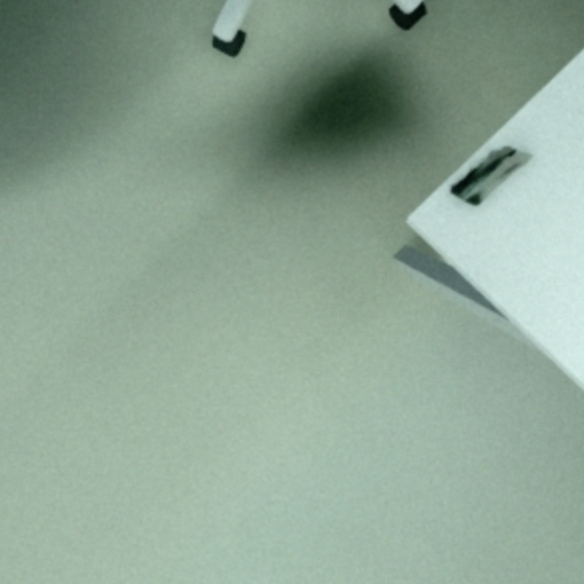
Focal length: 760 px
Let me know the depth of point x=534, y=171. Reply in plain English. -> 69.4 centimetres from the camera.
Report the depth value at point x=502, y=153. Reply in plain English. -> I'd estimate 68.8 centimetres.
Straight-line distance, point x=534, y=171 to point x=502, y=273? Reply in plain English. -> Roughly 9.6 centimetres in a straight line.
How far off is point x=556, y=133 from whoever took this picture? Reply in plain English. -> Close to 69.5 centimetres.
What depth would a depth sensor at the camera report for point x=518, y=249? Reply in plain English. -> The camera is 69.2 centimetres from point x=518, y=249.
